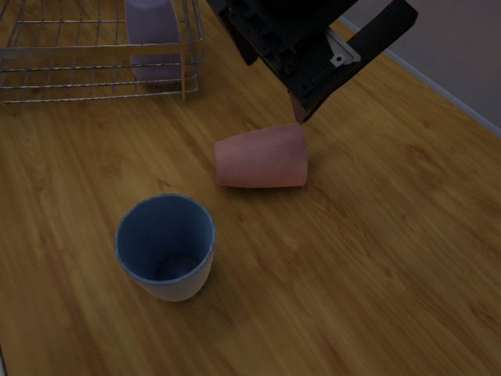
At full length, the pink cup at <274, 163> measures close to 0.106 m.
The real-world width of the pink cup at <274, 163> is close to 0.069 m.
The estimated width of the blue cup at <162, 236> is 0.082 m.
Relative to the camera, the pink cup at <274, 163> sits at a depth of 0.355 m.
